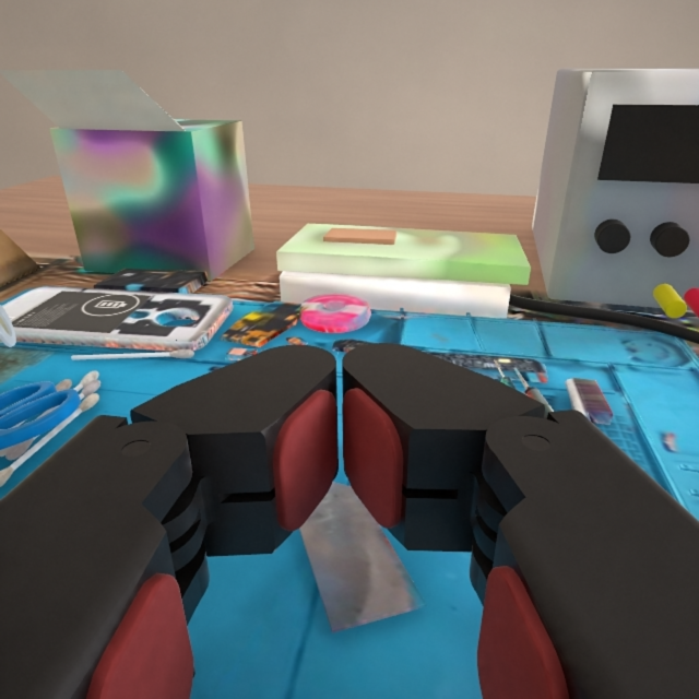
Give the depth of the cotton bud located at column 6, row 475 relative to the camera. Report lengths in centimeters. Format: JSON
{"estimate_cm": 21.7}
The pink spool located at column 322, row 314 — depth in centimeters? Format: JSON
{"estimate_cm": 34.4}
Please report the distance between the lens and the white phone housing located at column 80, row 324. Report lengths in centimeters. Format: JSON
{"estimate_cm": 33.2}
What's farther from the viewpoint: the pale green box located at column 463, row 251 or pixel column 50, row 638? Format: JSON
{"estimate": "pale green box located at column 463, row 251"}
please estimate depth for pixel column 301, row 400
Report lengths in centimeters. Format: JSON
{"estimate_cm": 13.6}
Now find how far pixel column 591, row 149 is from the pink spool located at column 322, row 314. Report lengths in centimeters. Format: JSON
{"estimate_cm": 20.3}
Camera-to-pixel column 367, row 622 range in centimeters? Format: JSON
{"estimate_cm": 16.2}
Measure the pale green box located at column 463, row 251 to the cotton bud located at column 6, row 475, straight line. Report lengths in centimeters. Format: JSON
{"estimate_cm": 30.0}
